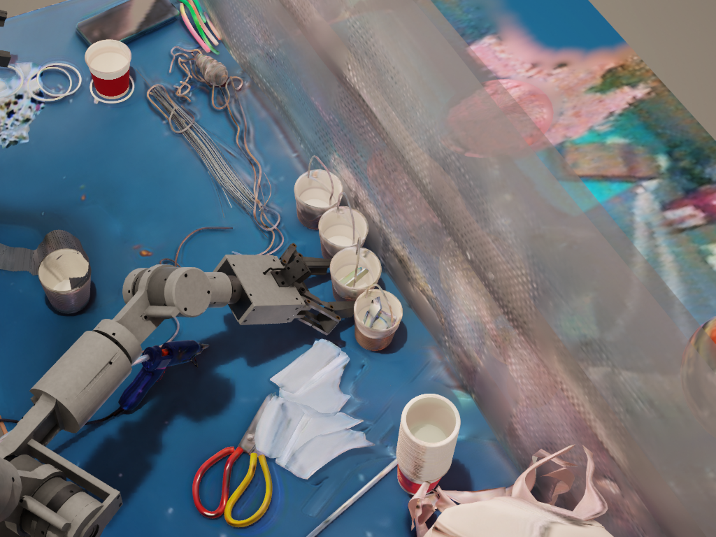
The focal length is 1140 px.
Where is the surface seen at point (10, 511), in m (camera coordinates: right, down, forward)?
(-0.335, 0.234, 1.099)

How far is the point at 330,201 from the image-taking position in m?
1.697

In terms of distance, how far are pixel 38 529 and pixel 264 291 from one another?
471mm

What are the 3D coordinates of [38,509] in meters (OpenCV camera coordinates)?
(-0.323, 0.243, 1.154)

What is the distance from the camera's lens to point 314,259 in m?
1.662

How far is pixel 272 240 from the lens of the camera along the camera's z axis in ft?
5.702

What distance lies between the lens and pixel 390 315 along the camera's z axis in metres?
1.633

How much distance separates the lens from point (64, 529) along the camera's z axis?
1.152 m

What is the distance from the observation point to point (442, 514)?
1.329m

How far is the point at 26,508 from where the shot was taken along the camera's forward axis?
1158mm

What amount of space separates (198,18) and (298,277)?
0.639 meters

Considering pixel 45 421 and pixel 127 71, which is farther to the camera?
pixel 127 71

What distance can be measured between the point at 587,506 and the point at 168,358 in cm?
59.0

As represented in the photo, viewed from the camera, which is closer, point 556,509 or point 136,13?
point 556,509

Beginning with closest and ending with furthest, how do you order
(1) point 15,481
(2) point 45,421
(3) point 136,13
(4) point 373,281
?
(1) point 15,481 → (2) point 45,421 → (4) point 373,281 → (3) point 136,13

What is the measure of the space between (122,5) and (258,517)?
95.5 cm

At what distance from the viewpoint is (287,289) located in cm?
155.5
